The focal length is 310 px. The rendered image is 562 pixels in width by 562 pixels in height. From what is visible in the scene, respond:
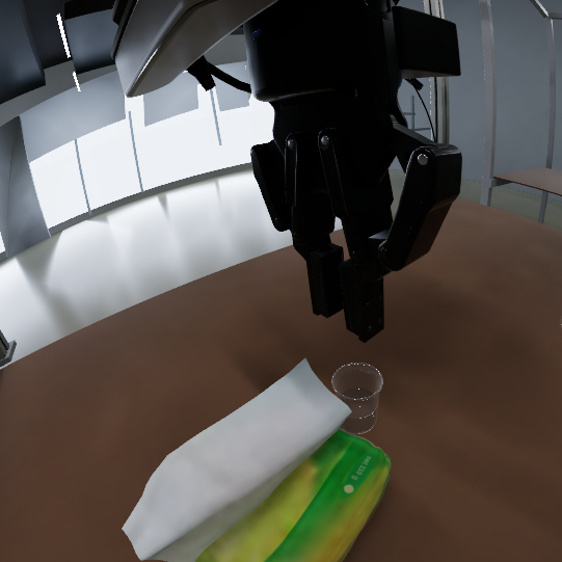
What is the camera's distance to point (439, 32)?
0.351ft

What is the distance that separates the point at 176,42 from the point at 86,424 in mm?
344

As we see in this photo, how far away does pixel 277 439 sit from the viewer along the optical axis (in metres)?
0.13

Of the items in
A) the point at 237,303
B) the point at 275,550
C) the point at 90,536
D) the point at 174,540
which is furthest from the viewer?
the point at 237,303

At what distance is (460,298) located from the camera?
36.7cm

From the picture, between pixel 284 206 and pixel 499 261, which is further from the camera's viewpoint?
pixel 499 261

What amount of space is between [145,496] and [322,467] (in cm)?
9.7

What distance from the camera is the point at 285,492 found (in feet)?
0.46

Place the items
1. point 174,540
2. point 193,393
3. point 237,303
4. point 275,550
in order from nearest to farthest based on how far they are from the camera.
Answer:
point 174,540 < point 275,550 < point 193,393 < point 237,303

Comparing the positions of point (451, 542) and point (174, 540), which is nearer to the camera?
point (174, 540)

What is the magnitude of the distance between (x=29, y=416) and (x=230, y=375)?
279mm

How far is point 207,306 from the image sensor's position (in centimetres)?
44.2

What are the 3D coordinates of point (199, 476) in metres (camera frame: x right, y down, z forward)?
(-0.035, 0.077, 0.106)

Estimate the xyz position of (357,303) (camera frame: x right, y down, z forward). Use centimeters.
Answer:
(4.3, 1.3, 17.2)

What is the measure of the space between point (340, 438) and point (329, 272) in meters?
0.10

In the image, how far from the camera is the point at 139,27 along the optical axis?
0.245 ft

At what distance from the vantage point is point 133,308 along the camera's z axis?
18.77 inches

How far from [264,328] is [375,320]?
0.21 m

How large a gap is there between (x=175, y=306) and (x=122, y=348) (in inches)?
4.18

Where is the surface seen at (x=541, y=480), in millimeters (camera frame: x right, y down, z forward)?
(192, 148, 140)

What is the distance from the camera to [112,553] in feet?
0.49

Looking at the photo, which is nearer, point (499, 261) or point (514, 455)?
point (514, 455)

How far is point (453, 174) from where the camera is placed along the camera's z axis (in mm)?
107
